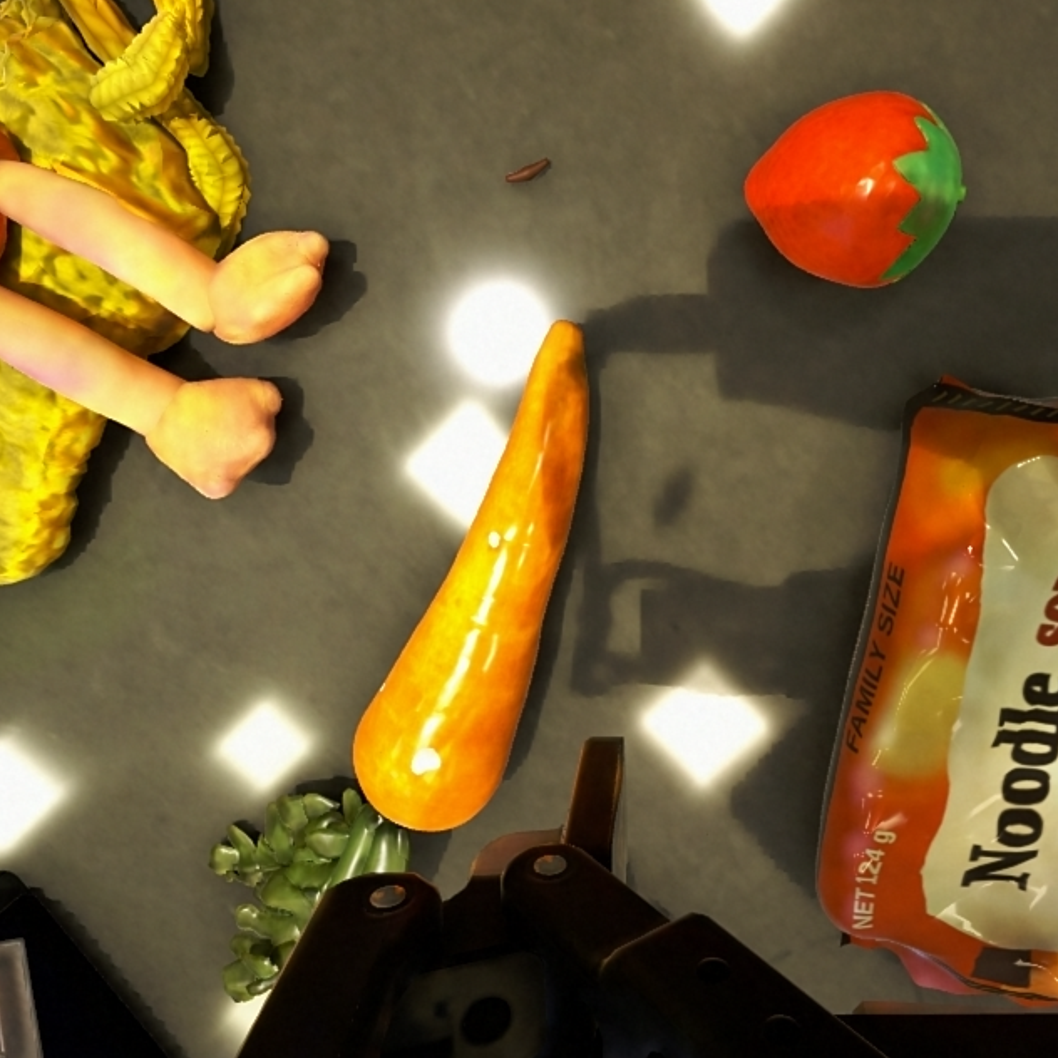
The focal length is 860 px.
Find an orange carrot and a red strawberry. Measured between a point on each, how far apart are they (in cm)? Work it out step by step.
Orange carrot: at (436, 717), depth ~ 21.7 cm
Red strawberry: at (871, 158), depth ~ 18.7 cm
Gap across the image ~ 16.5 cm
Depth gap = 21.7 - 18.7 = 3.0 cm
Straight-line distance = sqrt(gap across the image**2 + depth gap**2) = sqrt(16.5**2 + 3.0**2) = 16.8 cm
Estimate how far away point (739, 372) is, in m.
0.238
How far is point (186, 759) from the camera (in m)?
0.260
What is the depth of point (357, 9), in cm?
22.7
